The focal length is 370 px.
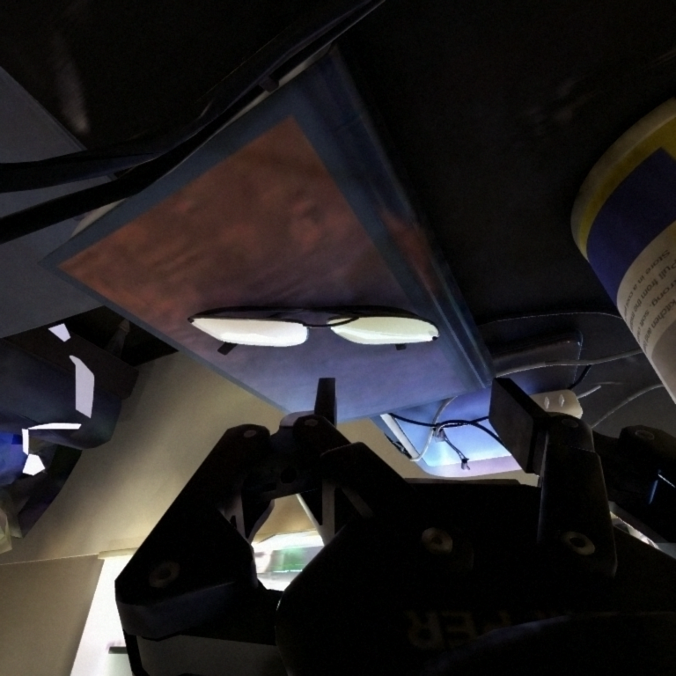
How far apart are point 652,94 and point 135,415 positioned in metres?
1.48

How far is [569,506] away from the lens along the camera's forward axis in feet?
0.25

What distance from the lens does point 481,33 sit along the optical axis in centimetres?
15.0

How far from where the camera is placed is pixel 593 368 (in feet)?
1.18

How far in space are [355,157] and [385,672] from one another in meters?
0.14

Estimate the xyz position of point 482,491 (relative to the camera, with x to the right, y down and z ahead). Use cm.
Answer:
(3.5, 3.7, 9.0)

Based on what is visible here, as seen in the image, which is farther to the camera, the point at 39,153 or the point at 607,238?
the point at 39,153

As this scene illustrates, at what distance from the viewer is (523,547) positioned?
74mm

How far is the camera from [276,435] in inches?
4.75

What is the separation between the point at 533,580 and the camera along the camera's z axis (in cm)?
6.7

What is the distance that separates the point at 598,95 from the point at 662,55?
24mm

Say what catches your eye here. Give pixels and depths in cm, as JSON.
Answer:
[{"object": "long white cable", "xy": [612, 356], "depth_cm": 28.1}, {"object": "glasses", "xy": [247, 328], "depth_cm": 19.1}]

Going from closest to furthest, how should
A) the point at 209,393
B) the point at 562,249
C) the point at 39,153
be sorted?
the point at 562,249 < the point at 39,153 < the point at 209,393

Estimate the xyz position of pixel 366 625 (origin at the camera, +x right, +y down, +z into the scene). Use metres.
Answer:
(0.005, 0.046, 0.060)

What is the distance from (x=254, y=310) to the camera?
195 millimetres

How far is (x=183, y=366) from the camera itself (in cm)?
134.4

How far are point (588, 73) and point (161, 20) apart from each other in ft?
0.58

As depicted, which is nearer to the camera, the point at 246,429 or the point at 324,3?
the point at 324,3
